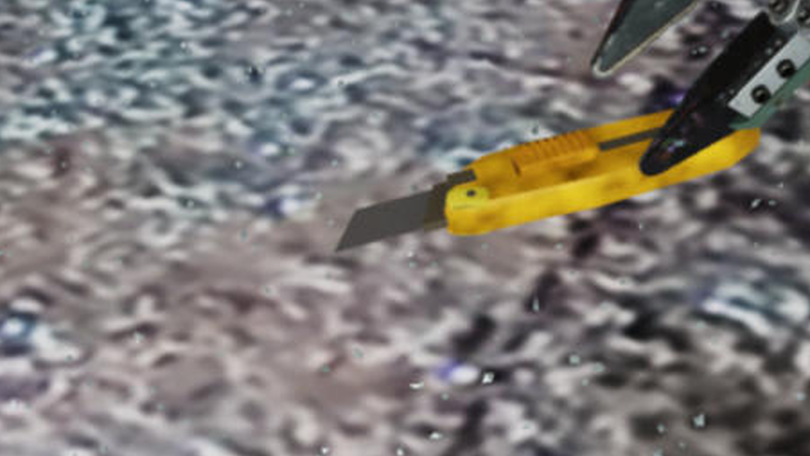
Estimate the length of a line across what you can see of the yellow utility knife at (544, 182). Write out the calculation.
Physical size ≈ 2.5 cm
Opposite edges: (534, 140), (553, 217)
Apparent size = √((553 − 534)² + (217 − 140)²) = 79 px
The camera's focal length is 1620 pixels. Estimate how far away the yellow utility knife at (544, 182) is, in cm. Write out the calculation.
Distance from the camera = focal length × physical size / apparent size = 1620 × 2.5 / 79 = 51.3 cm
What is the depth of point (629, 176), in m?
0.508
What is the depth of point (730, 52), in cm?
46.3
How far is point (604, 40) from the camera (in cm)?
51.9
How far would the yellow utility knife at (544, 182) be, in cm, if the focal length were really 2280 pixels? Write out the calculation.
Distance from the camera = focal length × physical size / apparent size = 2280 × 2.5 / 79 = 72.2 cm
